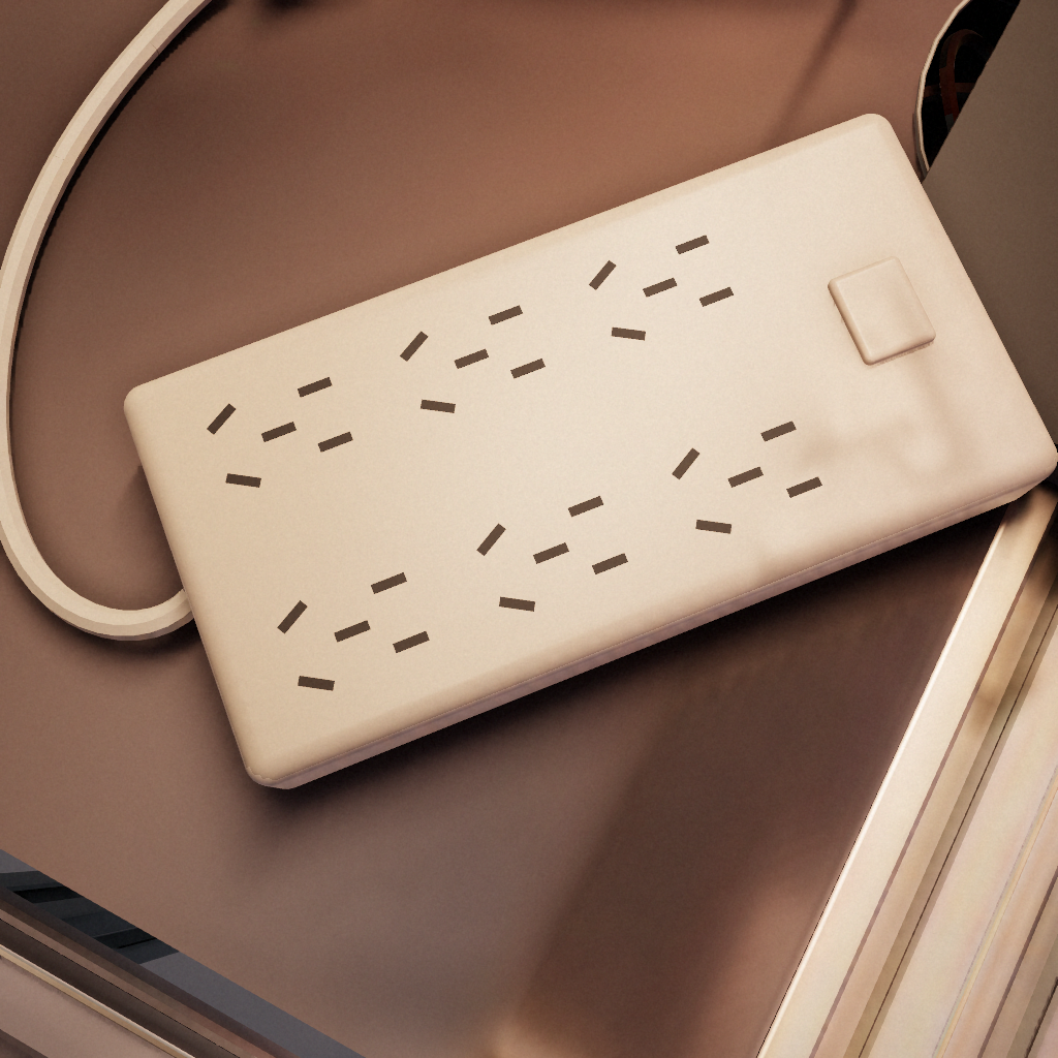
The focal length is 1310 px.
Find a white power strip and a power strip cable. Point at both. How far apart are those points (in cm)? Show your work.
White power strip: at (763, 434), depth ~ 26.5 cm
Power strip cable: at (39, 205), depth ~ 30.2 cm
Offset across the image ~ 16.9 cm
Depth offset = 30.2 - 26.5 = 3.7 cm
Straight-line distance = sqrt(offset across the image**2 + depth offset**2) = sqrt(16.9**2 + 3.7**2) = 17.3 cm
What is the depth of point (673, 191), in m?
0.278
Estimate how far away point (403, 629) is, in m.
0.257
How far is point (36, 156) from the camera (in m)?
0.313
